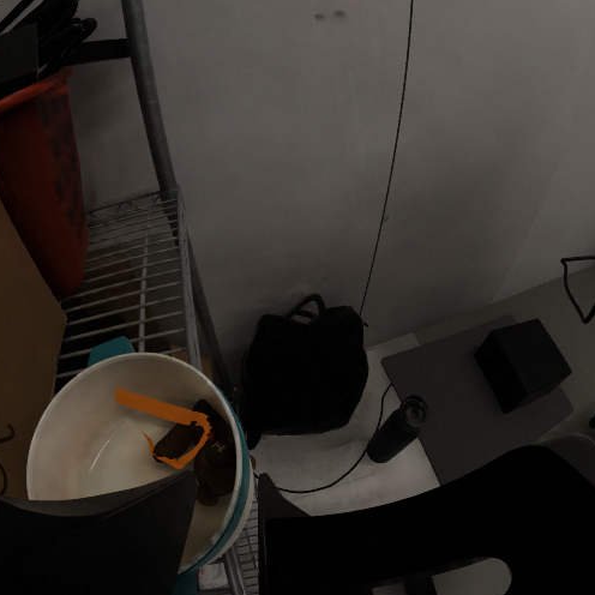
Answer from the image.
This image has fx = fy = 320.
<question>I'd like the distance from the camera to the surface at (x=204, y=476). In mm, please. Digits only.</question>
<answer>149</answer>
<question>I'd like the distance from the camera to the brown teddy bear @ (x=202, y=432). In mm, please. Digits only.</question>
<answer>169</answer>
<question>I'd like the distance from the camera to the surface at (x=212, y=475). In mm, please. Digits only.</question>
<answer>149</answer>
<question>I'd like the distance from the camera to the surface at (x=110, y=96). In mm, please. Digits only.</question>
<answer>353</answer>
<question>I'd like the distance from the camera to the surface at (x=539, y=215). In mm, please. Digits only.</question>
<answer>976</answer>
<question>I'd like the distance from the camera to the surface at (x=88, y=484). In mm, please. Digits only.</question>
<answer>154</answer>
